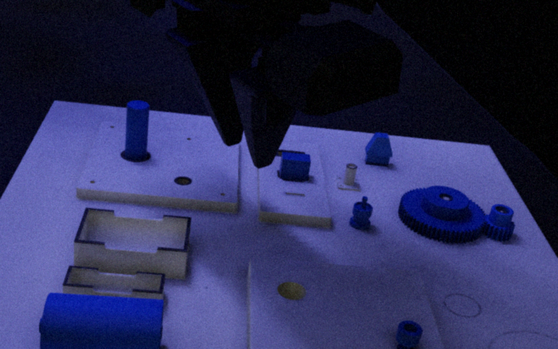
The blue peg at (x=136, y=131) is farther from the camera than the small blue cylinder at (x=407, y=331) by 15.0 centimetres.
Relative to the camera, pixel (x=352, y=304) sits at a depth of 45.3 centimetres.
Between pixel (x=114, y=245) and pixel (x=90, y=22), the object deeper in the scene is pixel (x=90, y=22).
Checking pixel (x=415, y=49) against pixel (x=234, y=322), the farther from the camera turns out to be pixel (x=415, y=49).
